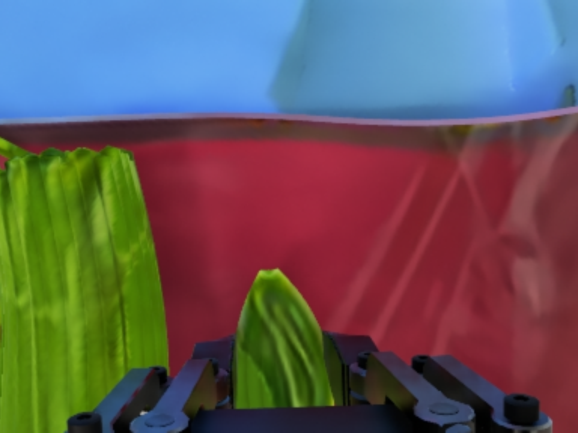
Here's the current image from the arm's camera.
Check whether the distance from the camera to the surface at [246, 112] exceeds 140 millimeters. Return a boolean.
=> True
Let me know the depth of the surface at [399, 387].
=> The surface at [399, 387] sits about 13.6 centimeters away.
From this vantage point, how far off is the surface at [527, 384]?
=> About 22.4 centimeters from the camera.
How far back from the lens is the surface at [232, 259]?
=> It's roughly 24.7 centimeters from the lens.
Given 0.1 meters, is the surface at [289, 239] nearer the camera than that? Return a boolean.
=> False
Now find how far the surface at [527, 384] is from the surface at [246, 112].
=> My estimate is 14.0 centimeters.
